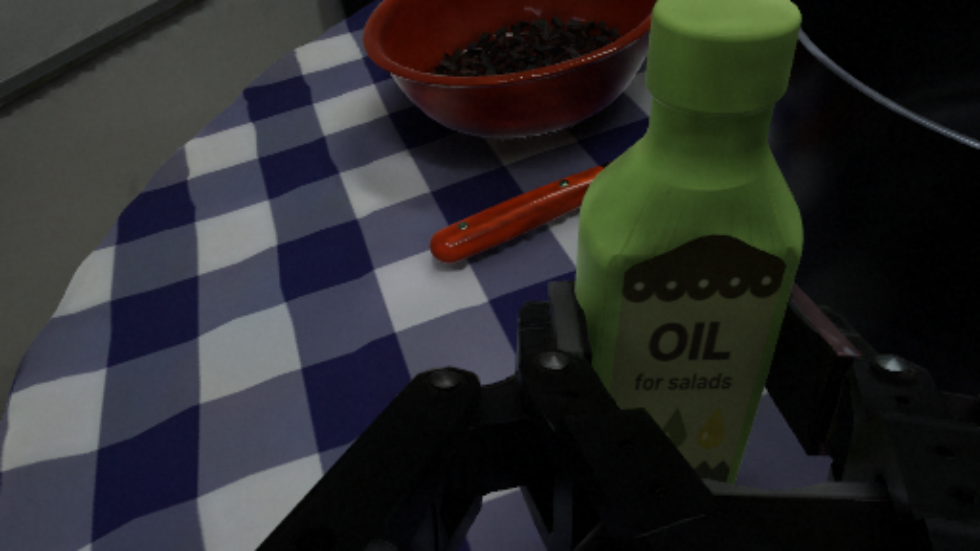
How far left or right should I steer the arm to line up with the red-handled spoon? Tell me briefly.

Measured left/right from the fingertips, the red-handled spoon sits 49 millimetres left.

How far should the end effector advance along its axis to be level with the red-handled spoon? Tell me briefly.

The approach depth from the fingertips to the red-handled spoon is about 146 millimetres.

